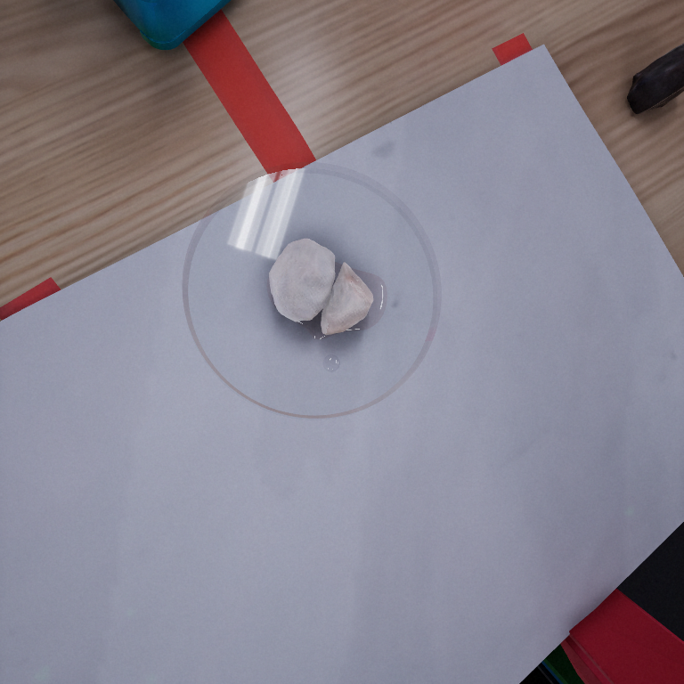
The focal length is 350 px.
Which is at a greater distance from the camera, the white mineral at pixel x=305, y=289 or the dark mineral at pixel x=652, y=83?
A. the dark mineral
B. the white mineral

A

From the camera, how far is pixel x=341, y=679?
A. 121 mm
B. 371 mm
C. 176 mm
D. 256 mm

A

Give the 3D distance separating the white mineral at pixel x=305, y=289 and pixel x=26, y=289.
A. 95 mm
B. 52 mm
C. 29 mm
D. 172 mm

A

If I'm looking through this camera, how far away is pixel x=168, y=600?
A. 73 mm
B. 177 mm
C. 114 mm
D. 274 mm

C

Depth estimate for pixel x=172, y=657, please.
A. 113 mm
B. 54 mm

A

